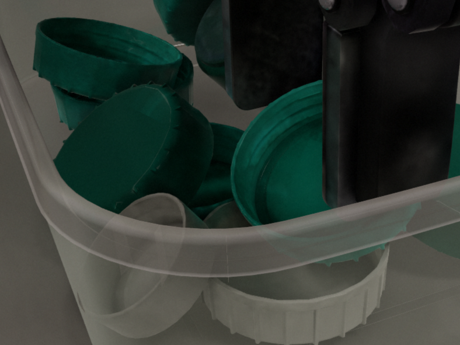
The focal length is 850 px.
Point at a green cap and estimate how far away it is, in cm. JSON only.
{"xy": [126, 51], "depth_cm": 25.6}
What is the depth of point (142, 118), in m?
0.19
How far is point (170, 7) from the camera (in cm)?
26.3
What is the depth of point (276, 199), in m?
0.18
